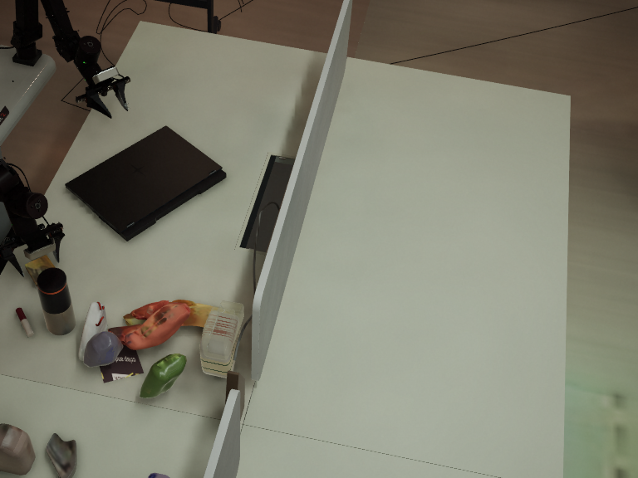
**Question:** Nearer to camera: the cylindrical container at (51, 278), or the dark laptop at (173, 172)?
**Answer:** The cylindrical container

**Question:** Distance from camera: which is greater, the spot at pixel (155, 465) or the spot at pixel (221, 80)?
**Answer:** The spot at pixel (221, 80)

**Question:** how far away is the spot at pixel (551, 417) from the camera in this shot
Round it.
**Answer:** Approximately 2.2 meters

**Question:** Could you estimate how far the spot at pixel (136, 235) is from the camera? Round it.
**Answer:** Approximately 2.4 meters

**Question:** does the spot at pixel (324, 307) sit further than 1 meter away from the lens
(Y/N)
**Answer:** Y

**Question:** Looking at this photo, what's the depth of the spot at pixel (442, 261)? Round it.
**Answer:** Approximately 2.5 meters

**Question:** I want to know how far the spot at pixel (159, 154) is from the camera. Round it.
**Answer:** Approximately 2.6 meters

